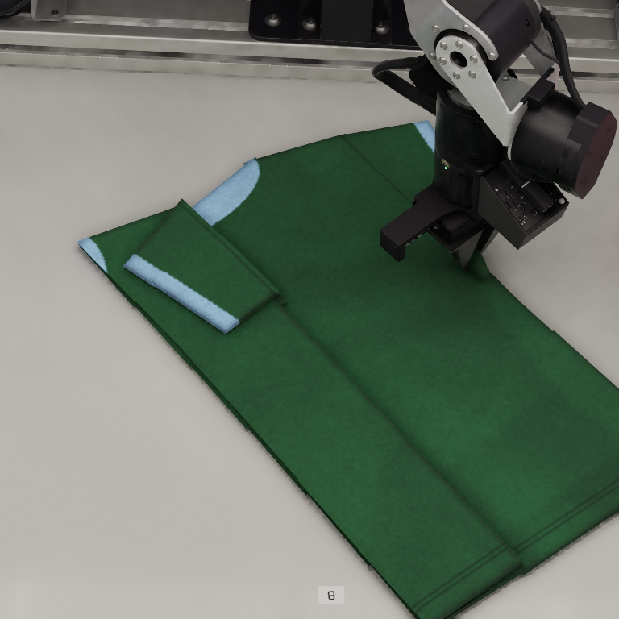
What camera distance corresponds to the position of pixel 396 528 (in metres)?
1.22

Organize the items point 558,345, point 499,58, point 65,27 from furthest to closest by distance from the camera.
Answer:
point 65,27 → point 558,345 → point 499,58

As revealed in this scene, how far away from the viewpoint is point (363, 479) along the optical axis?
4.069ft

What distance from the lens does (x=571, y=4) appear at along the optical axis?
5.021ft

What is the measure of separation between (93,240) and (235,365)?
0.17m

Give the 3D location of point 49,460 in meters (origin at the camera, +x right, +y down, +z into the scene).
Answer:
(-0.186, 0.108, 1.248)

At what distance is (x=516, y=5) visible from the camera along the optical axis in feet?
3.81

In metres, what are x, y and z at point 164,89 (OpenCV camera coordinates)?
(-0.124, -0.188, 1.493)

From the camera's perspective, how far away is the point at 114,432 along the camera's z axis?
1.27m

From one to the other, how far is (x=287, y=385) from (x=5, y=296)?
0.23m

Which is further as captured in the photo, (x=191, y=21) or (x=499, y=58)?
(x=191, y=21)

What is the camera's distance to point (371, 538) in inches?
47.63

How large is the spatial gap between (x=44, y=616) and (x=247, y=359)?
0.25m

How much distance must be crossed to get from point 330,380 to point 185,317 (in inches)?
4.81

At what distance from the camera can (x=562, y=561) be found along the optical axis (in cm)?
121.7

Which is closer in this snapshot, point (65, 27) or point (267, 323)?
point (267, 323)

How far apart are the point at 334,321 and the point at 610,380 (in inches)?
8.41

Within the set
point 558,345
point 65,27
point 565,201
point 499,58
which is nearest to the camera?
point 499,58

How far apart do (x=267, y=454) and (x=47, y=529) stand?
16.7 centimetres

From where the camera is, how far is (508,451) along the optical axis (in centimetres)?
126.7

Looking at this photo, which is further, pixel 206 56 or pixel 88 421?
pixel 206 56

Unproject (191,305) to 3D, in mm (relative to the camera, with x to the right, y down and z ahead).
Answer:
(-90, -3, 1327)

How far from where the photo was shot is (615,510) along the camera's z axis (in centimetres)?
124.0
